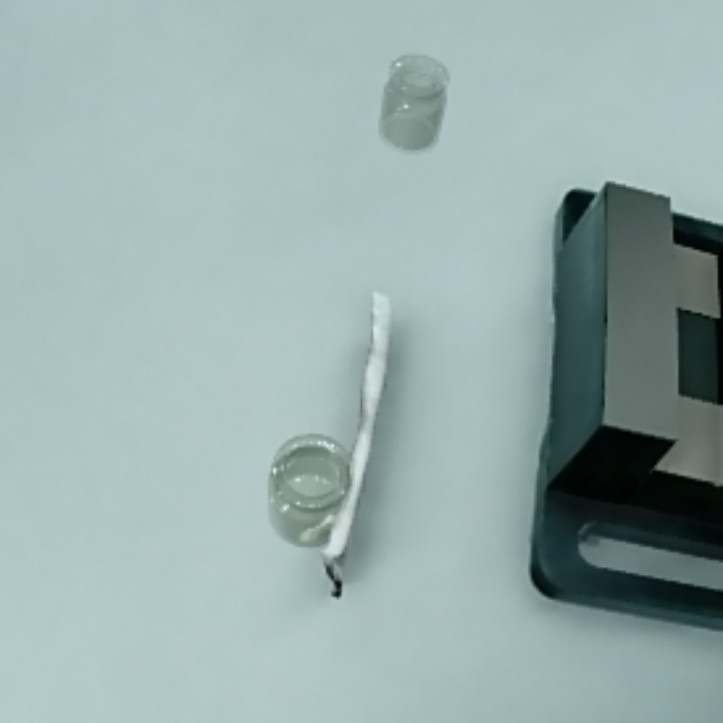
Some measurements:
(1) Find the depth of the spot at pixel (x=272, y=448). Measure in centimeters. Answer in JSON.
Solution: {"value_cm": 23.7}
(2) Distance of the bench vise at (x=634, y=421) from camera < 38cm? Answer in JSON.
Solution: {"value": true}
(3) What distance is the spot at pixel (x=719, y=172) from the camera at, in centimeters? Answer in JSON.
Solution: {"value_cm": 30.9}
